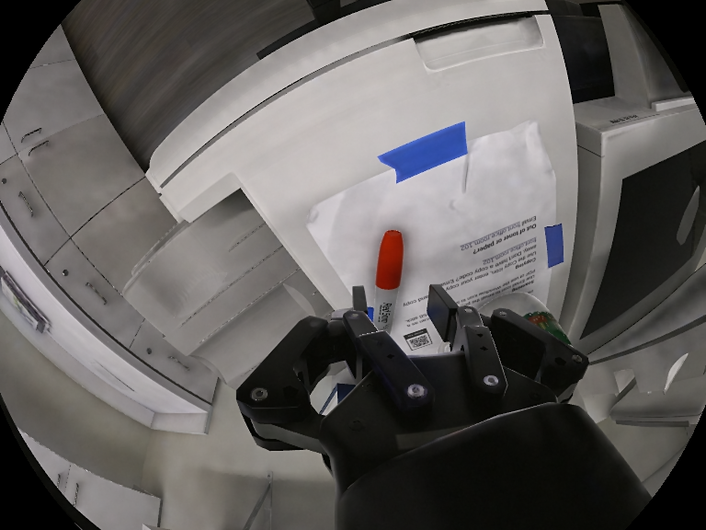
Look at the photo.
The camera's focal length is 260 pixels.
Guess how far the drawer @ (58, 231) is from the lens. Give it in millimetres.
494
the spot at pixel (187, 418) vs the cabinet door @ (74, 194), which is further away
spot at pixel (187, 418)
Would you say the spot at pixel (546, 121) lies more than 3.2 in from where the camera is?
Yes.
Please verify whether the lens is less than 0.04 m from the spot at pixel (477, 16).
No.
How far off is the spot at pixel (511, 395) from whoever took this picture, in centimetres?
6.9
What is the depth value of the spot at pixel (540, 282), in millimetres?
250
